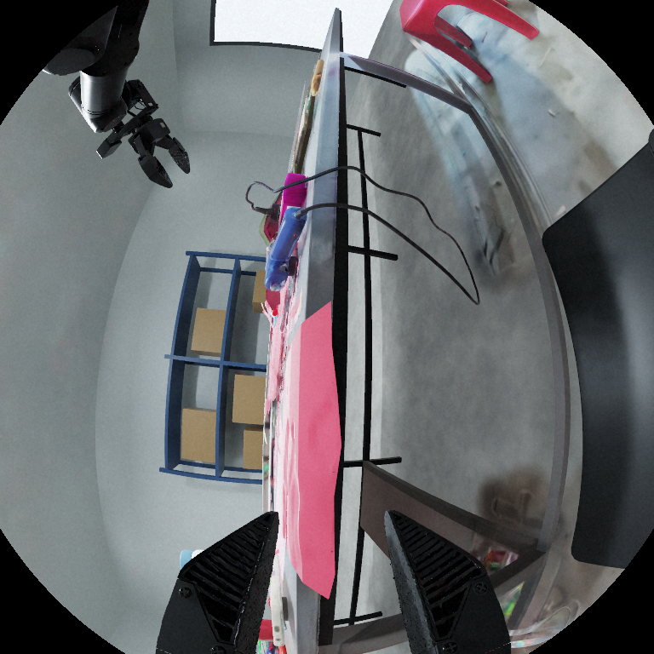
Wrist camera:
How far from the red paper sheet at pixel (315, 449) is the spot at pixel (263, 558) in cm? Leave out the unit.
9.0
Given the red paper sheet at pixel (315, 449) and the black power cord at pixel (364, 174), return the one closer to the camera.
red paper sheet
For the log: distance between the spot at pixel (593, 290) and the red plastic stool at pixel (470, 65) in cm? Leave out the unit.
113.7
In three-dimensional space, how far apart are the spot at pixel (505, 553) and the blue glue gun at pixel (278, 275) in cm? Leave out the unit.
72.2
